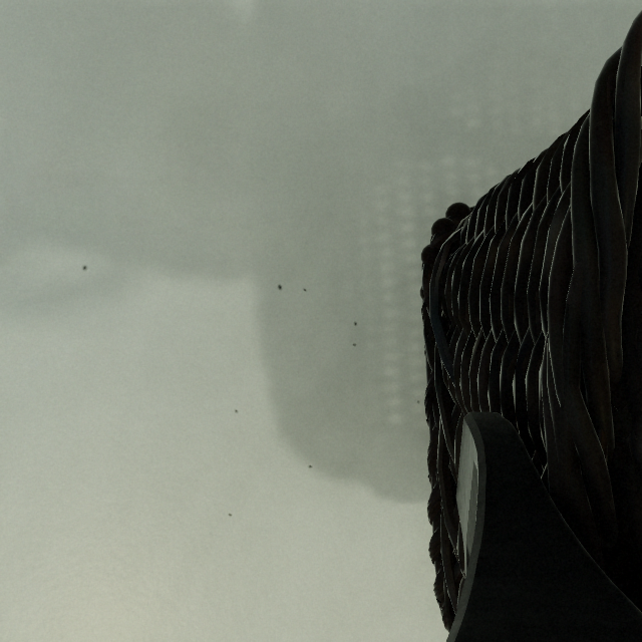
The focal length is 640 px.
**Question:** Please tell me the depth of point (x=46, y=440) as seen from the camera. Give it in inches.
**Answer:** About 8 inches.

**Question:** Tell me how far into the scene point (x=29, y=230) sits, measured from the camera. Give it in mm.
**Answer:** About 202 millimeters.

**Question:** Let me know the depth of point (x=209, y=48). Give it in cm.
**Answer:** About 22 centimeters.

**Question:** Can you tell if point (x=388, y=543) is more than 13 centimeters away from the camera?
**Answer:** Yes.

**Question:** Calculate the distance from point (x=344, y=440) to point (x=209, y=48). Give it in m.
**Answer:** About 0.15 meters.

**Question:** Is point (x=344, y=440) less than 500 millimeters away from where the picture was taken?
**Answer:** Yes.

